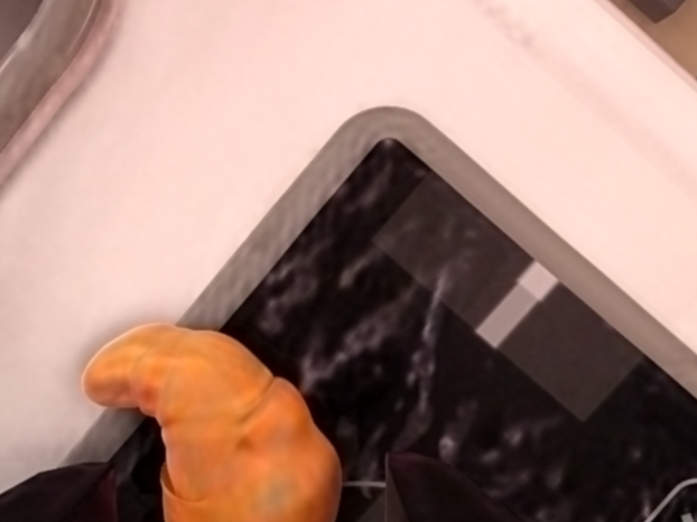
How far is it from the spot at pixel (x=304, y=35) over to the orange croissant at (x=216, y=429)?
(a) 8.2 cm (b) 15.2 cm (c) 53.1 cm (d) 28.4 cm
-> a
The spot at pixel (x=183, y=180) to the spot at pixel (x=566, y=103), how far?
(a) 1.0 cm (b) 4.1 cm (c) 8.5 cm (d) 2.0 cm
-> c
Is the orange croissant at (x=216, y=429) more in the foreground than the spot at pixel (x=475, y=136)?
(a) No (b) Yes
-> b
